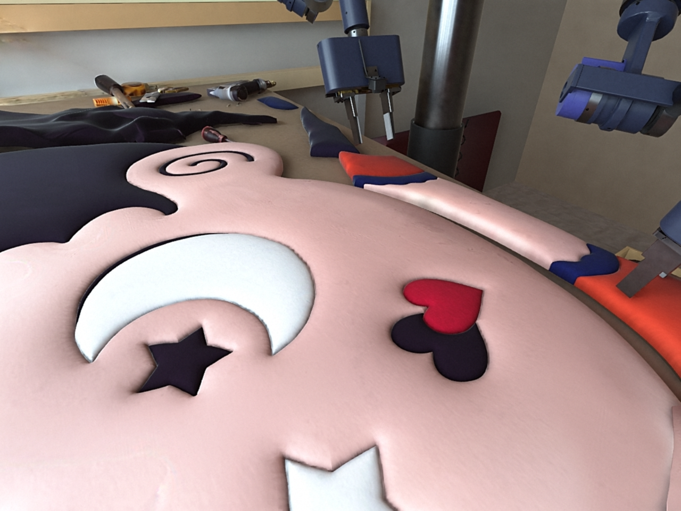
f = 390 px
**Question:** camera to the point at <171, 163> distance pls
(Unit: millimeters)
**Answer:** 739

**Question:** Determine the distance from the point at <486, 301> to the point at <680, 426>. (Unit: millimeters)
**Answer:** 183

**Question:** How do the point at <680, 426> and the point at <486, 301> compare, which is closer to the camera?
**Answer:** point at <680, 426>

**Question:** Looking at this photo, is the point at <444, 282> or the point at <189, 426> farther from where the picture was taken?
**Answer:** point at <444, 282>

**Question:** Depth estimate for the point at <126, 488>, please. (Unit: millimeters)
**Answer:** 258

